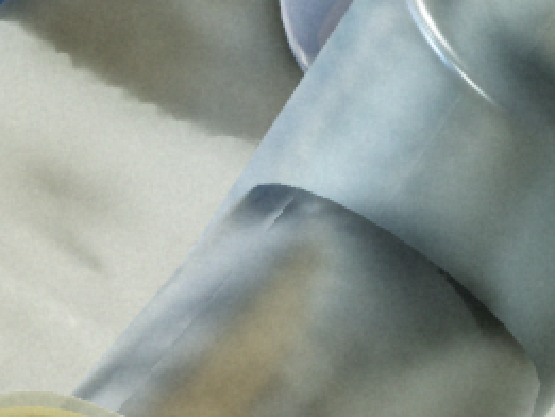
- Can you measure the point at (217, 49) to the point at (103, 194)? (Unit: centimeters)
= 4.3
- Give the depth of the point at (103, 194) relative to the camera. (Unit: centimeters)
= 55.2
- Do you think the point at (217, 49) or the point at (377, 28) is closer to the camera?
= point at (377, 28)
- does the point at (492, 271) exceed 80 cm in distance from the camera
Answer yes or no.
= No.
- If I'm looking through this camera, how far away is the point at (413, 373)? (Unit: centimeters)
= 41.9
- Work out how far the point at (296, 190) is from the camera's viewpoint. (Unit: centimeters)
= 44.0
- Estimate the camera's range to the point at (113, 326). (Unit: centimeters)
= 53.4
